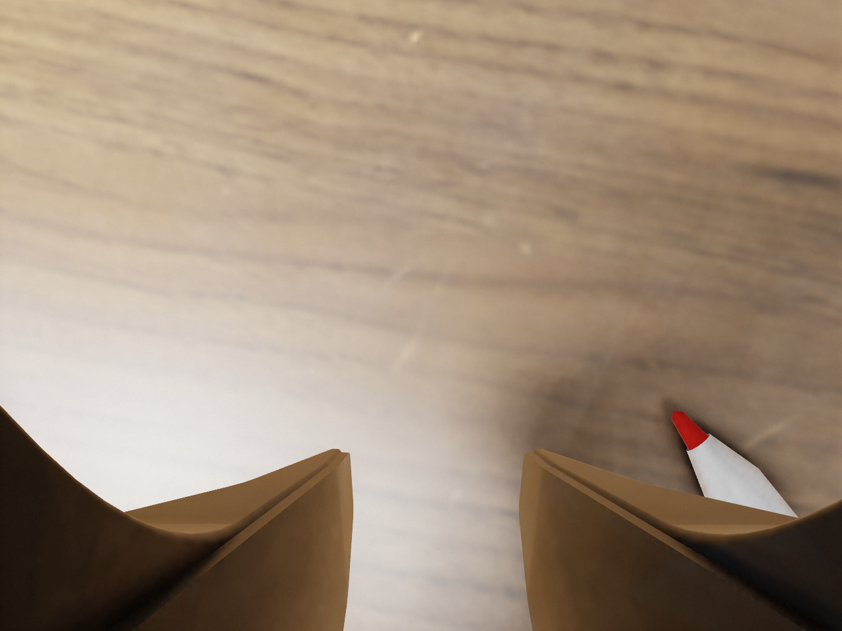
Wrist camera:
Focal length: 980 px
The approach-axis offset between the TCP and the spot at pixel (650,114) is 0.080m.
The approach-axis offset between the TCP and the spot at pixel (660,144) is 0.076m.
The approach-axis offset between the TCP and the spot at pixel (164,223) is 0.070m.
